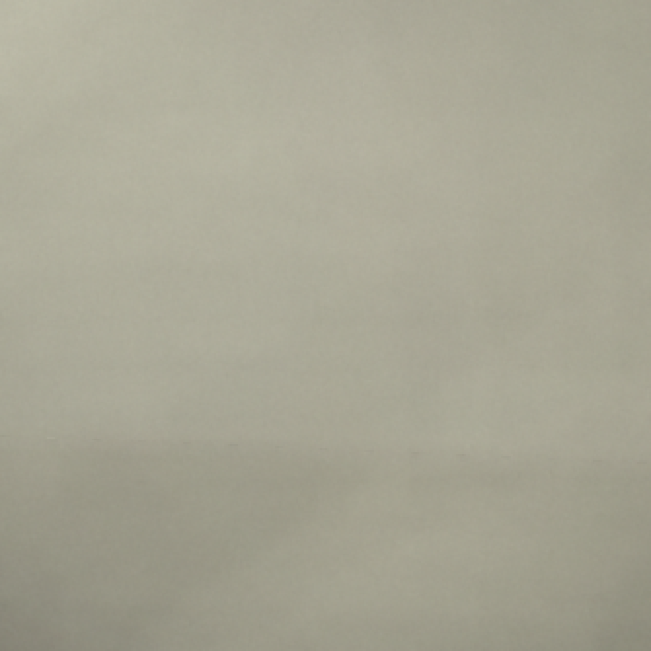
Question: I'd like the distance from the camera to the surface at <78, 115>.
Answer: 2.6 inches

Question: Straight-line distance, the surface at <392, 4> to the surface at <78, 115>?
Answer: 0.6 inches

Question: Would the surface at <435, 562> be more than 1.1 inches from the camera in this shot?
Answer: yes

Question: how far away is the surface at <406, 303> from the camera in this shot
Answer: 2.6 inches

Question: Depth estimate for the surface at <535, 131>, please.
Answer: 2.6 inches

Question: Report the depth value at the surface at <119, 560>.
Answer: 2.8 inches

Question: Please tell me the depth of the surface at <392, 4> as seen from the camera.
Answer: 2.6 inches

